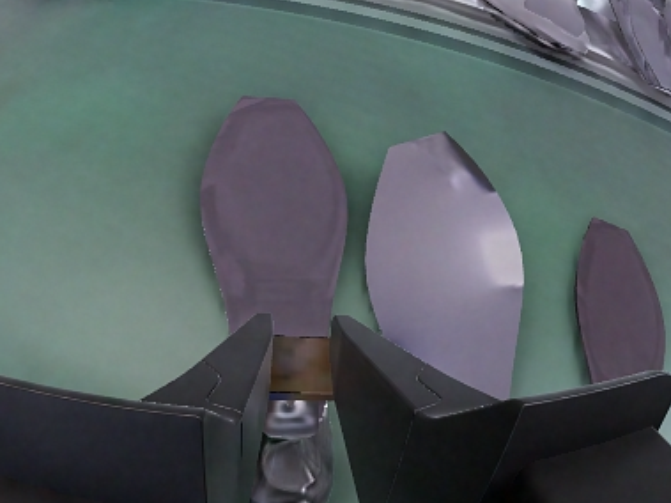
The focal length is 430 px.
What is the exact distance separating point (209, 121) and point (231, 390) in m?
0.24

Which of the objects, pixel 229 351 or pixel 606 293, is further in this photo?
pixel 606 293

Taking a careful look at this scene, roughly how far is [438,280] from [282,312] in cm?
7.6

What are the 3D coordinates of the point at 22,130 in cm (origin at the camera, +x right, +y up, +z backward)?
(-21.7, 8.0, -23.7)

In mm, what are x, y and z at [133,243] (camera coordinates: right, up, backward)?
(-104, 2, -209)

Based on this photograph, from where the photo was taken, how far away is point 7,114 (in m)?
0.24

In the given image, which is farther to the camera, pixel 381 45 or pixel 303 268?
pixel 381 45

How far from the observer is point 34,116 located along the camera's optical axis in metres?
0.25

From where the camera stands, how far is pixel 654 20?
15.75 inches

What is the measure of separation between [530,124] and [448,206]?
0.16 m

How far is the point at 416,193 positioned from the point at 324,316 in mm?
80

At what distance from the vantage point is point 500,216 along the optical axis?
211 mm

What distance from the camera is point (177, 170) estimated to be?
23.9 centimetres

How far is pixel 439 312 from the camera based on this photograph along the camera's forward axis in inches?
8.01

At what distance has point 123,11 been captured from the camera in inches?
13.20

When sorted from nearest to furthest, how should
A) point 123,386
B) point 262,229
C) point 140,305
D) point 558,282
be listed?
point 123,386
point 140,305
point 262,229
point 558,282

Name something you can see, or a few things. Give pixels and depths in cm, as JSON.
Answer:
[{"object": "grey paddle-shaped slab", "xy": [250, 204], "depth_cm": 22.1}]

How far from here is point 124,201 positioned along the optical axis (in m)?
0.22
